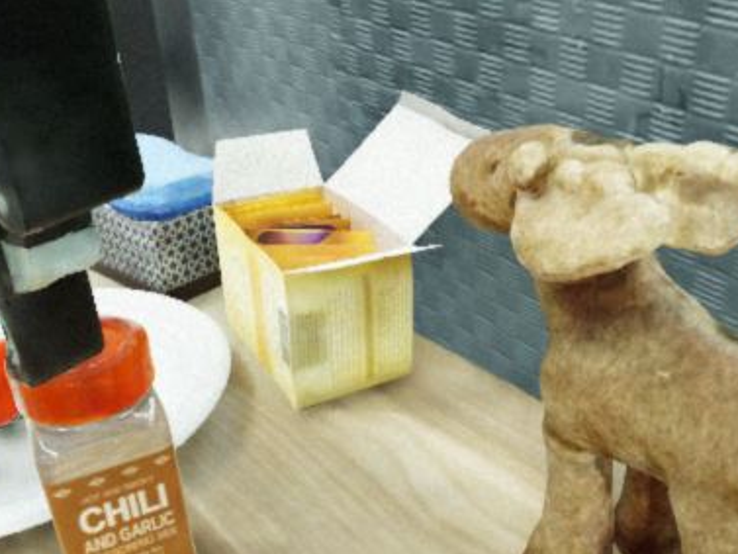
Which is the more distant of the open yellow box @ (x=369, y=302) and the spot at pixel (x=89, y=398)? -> Probably the open yellow box @ (x=369, y=302).
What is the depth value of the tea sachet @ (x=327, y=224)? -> Depth: 16.7 inches.
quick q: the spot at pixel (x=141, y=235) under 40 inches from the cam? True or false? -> True.
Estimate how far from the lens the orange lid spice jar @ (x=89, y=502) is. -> About 9.7 inches from the camera.
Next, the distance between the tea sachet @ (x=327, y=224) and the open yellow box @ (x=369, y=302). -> It comes to 2.7 inches.
